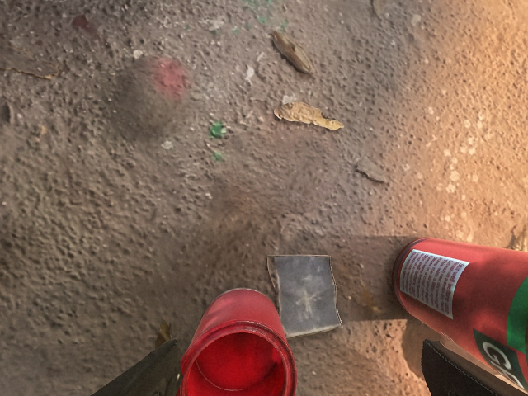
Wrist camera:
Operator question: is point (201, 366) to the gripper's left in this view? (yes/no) yes
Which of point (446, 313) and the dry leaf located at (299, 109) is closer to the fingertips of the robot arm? point (446, 313)
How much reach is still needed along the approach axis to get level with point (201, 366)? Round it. 0.08m
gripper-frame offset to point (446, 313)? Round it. 0.12m to the right, 0.04m down, 0.07m forward
